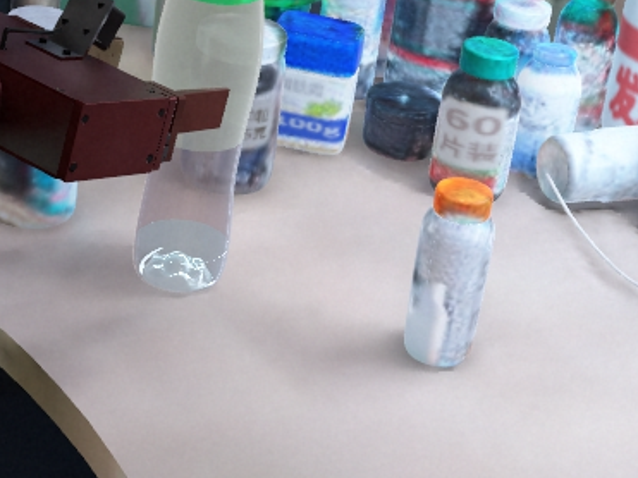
[request] Camera-to-surface at (348, 36) range, in feet?
[reply] ~5 ft.
[request] depth check: the surface at (344, 90) vs the white bottle at (444, 284), which is farther
[reply] The surface at (344, 90).
[request] Where along the depth axis is the surface at (365, 124), counting from the camera, in feet?
[reply] ~5 ft.
[request] If I'm looking through this camera, how far away is the surface at (425, 308), in feet?
[reply] ~4 ft.
[request] The surface at (365, 124) and the surface at (425, 308): distance, in feet?
[reply] ~1 ft.
[request] Distance of the surface at (21, 214) from the lens, in feet?
[reply] ~4 ft.
[request] how far is it the white bottle at (444, 284) to the surface at (344, 90)
In feet, please.
[reply] ~1 ft.
